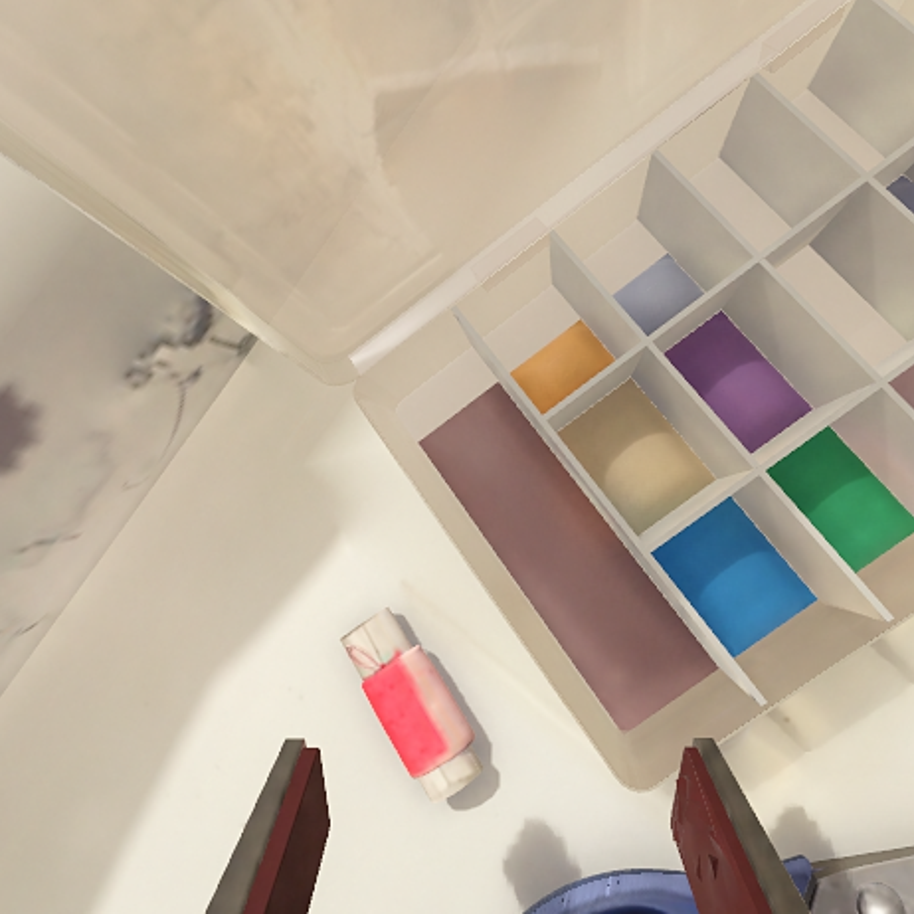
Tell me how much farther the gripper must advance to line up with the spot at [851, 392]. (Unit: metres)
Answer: Around 0.052 m.
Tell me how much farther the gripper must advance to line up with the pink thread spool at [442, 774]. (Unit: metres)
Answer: Around 0.031 m.
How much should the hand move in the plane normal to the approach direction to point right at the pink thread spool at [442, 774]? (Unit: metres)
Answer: Left 0.014 m, down 0.038 m.
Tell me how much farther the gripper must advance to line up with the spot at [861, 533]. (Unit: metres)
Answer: Around 0.044 m.
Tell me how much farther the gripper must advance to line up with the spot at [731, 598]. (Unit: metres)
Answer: Around 0.041 m.
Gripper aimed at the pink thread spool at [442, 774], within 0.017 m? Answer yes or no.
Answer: No.
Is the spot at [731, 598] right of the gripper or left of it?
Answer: Right.
